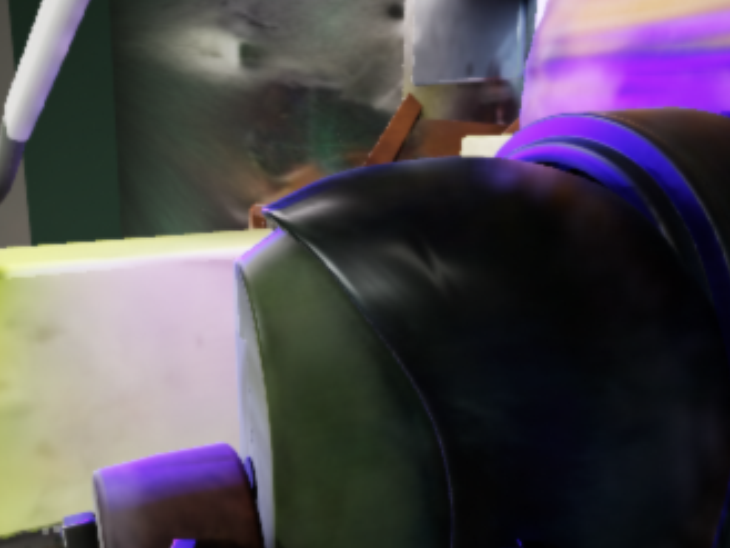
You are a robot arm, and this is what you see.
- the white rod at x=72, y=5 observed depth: 16.4 centimeters
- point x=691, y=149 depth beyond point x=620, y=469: 2.2 centimeters
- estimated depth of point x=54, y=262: 35.1 centimeters
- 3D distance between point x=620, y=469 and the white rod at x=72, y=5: 15.9 centimeters
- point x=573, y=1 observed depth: 19.9 centimeters
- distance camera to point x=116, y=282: 36.3 centimeters
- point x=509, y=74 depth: 79.7 centimeters
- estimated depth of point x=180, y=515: 10.7 centimeters
